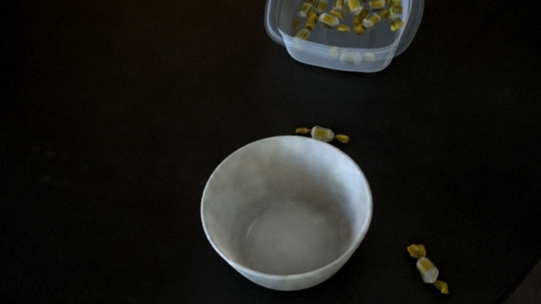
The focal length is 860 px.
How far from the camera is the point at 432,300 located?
0.830m

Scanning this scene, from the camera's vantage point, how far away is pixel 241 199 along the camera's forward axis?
2.873 feet

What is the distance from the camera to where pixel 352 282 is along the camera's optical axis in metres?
0.846

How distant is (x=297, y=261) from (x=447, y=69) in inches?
12.30

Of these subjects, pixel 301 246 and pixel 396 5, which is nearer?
pixel 301 246

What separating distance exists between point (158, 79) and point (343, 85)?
8.61 inches

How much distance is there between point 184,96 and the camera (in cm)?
99.9

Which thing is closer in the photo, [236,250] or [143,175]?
[236,250]

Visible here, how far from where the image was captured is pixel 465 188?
2.968 ft

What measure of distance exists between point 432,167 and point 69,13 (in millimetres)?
500

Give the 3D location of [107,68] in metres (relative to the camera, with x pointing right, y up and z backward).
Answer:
(-0.196, 0.100, -1.031)

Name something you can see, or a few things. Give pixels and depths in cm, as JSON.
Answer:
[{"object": "sweet", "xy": [339, 3], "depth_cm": 105.6}, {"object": "white bowl", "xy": [307, 190], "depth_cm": 89.0}]

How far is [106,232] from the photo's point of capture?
894mm

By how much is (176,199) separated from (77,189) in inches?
4.29

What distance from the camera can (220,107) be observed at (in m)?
0.986

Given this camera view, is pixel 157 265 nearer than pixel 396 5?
Yes

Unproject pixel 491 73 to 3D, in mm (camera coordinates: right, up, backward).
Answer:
(258, 92, -997)

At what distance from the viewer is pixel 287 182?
0.889m
